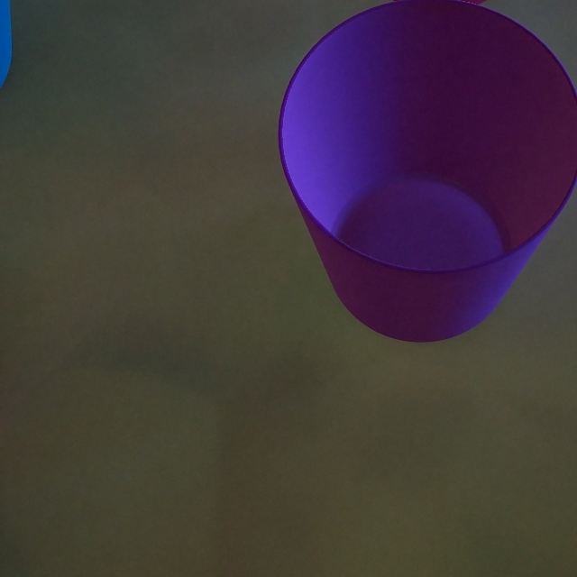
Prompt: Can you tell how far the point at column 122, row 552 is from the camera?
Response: 51.5 centimetres

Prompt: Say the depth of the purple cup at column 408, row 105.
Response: 52.3 centimetres

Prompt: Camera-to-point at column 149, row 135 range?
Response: 56.2 centimetres

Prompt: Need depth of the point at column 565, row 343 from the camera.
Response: 53.4 centimetres

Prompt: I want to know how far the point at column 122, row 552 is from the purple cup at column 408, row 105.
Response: 14.6 centimetres

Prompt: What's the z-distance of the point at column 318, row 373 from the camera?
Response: 53.3 centimetres

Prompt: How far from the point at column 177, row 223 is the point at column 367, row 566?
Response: 11.6 centimetres

